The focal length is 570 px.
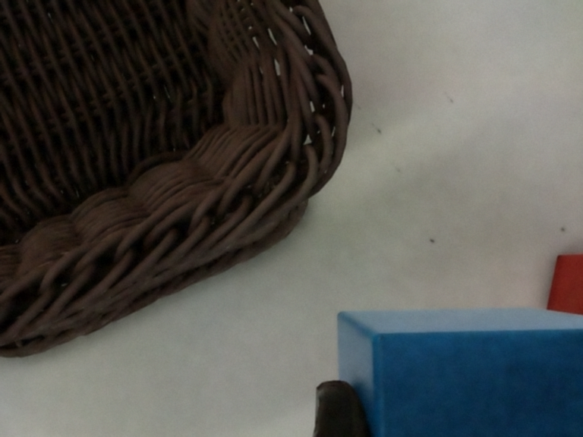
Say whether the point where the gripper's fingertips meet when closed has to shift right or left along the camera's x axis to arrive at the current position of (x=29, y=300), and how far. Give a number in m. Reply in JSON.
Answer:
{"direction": "left", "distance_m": 0.110}

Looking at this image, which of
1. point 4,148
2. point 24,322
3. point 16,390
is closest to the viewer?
point 24,322

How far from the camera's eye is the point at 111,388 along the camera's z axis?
0.291 metres

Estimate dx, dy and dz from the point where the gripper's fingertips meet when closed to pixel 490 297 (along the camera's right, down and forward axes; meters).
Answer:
(0.069, 0.001, 0.182)

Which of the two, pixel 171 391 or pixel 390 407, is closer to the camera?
pixel 390 407

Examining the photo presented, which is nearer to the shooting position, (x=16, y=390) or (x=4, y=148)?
(x=4, y=148)

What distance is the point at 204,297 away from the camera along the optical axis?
11.69 inches

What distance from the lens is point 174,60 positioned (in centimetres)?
21.9

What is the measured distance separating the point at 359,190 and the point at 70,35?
0.522 ft

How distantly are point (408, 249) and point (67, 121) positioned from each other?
0.589 feet

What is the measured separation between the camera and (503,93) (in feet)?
1.027

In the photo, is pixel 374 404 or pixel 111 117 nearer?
pixel 374 404

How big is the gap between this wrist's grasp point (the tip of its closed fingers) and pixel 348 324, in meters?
0.031

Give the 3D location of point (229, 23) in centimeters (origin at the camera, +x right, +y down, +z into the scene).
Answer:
(-2.1, -6.6, 19.1)

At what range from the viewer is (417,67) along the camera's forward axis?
313 mm

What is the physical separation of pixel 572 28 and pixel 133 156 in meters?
0.255

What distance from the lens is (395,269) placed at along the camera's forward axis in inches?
11.88

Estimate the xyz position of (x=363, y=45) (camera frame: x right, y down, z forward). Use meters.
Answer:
(0.040, -0.096, 0.313)

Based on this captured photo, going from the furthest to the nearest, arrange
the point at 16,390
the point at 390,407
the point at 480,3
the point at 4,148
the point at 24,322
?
the point at 480,3 → the point at 16,390 → the point at 4,148 → the point at 24,322 → the point at 390,407

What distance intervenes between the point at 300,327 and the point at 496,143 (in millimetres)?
147

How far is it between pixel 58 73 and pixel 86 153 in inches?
1.28

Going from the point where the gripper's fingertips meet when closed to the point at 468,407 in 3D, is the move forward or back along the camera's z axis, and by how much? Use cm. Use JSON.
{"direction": "back", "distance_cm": 2.9}

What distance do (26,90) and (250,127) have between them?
0.301 ft

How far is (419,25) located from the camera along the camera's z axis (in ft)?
1.034

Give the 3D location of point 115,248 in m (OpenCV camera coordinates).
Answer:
(-0.051, 0.009, 0.166)

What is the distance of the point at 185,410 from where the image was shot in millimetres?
291

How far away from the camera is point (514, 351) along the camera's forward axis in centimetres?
9.2
